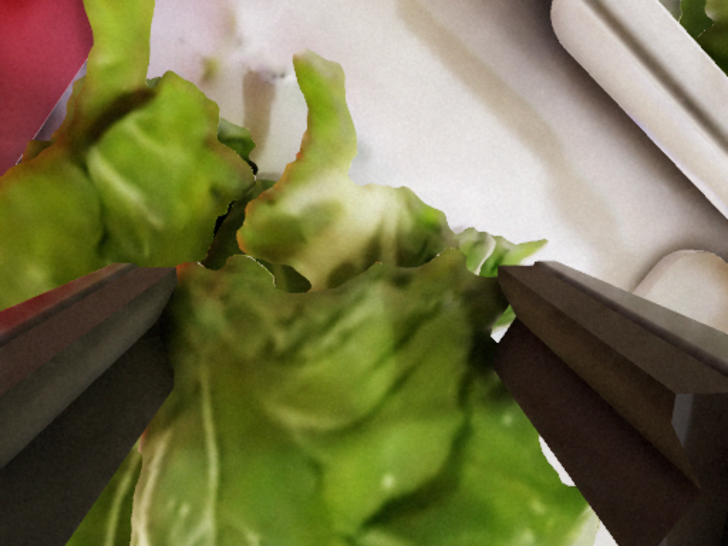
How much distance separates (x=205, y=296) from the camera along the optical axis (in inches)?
3.69

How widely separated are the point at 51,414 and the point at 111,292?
0.023m

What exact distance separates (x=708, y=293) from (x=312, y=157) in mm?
166

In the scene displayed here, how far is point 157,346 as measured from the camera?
0.092 m

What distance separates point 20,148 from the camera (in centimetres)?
18.2

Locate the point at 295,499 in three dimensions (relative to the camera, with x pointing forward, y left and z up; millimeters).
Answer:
(93, 13, -43)

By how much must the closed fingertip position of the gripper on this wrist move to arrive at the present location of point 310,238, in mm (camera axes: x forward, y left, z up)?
(20, 8, 16)

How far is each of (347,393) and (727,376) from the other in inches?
2.30

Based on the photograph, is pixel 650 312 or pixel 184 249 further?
pixel 184 249

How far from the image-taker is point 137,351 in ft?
0.280

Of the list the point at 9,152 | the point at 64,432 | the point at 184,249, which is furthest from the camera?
the point at 9,152

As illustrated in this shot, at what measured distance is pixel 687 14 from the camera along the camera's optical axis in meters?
0.185

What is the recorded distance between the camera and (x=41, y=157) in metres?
0.141

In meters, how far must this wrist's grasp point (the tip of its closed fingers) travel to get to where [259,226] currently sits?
0.042

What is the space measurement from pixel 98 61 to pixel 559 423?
146 millimetres

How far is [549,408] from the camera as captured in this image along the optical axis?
0.077 meters

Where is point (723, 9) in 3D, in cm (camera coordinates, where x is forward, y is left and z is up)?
(14.6, -10.6, 7.8)

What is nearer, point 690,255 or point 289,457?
point 289,457

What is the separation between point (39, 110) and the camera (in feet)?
0.582

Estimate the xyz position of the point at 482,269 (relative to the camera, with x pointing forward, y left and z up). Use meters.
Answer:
(0.156, -0.037, 0.001)

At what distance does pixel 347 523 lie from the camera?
3.72 inches

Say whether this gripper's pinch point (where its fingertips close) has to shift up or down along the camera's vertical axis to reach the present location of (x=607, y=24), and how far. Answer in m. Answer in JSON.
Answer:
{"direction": "up", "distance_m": 0.072}

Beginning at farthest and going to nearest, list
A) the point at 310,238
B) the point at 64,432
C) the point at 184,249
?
1. the point at 184,249
2. the point at 310,238
3. the point at 64,432

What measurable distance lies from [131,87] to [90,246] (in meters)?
0.047

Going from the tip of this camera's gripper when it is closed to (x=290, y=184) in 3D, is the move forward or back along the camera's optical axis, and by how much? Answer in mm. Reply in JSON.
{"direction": "forward", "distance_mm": 25}

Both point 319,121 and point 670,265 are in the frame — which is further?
point 670,265
